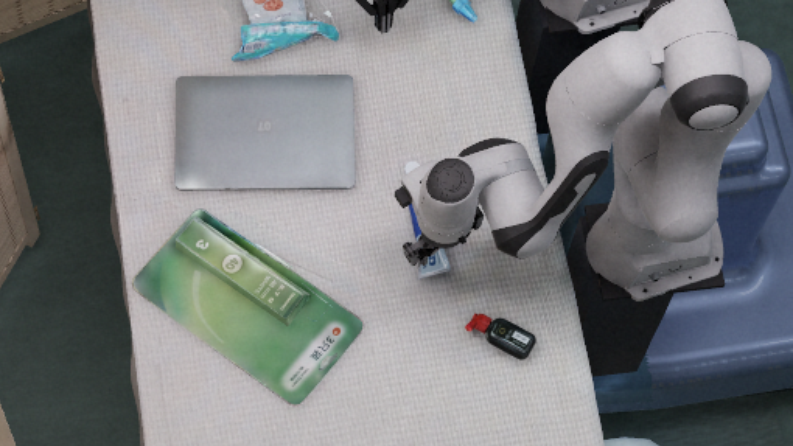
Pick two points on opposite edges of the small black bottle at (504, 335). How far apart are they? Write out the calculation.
Actual size ≈ 7.9 cm
Endpoints: (488, 327), (532, 349)
Size in the image = √((532 - 488)² + (349 - 327)²) = 49 px
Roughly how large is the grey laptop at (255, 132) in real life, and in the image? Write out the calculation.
Actual size ≈ 30.3 cm
Endpoints: (175, 133), (354, 131)
Size in the image = √((354 - 175)² + (133 - 131)²) = 179 px
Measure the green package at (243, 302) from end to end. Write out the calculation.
Actual size ≈ 35.6 cm
Endpoints: (163, 244), (334, 367)
Size in the image = √((334 - 163)² + (367 - 244)²) = 211 px
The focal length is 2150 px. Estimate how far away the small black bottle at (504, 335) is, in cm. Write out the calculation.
Depth = focal length · actual size / size in the image = 2150 · 7.9 / 49 = 346.6 cm
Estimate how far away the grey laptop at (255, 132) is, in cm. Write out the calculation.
Depth = focal length · actual size / size in the image = 2150 · 30.3 / 179 = 363.9 cm
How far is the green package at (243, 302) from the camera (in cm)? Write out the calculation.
Depth = focal length · actual size / size in the image = 2150 · 35.6 / 211 = 362.7 cm
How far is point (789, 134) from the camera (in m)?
4.128
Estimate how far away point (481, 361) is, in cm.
352.1
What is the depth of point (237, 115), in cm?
367.4
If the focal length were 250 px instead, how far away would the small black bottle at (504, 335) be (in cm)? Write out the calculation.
Depth = focal length · actual size / size in the image = 250 · 7.9 / 49 = 40.3 cm
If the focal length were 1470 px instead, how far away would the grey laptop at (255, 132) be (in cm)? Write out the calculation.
Depth = focal length · actual size / size in the image = 1470 · 30.3 / 179 = 248.8 cm
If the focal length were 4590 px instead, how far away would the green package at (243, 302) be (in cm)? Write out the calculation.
Depth = focal length · actual size / size in the image = 4590 · 35.6 / 211 = 774.4 cm
